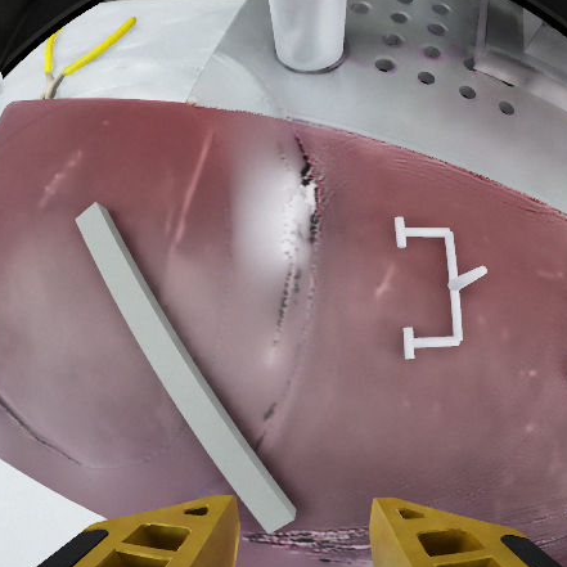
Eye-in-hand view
From the camera, how far is the yellow handled cutters at (50,82)?
A: 30 centimeters B: 47 centimeters C: 74 centimeters D: 116 centimeters
Answer: A
please estimate depth for the grey bar at (229,454)
A: 15 centimeters B: 7 centimeters C: 4 centimeters
Answer: A
I need to know which of the point at (325,21) and the point at (278,43) is farther from the camera.
A: the point at (278,43) B: the point at (325,21)
Answer: A
Looking at this photo, is the point at (322,40) or the point at (463,14) farther from where the picture was taken?
A: the point at (463,14) B: the point at (322,40)
Answer: A
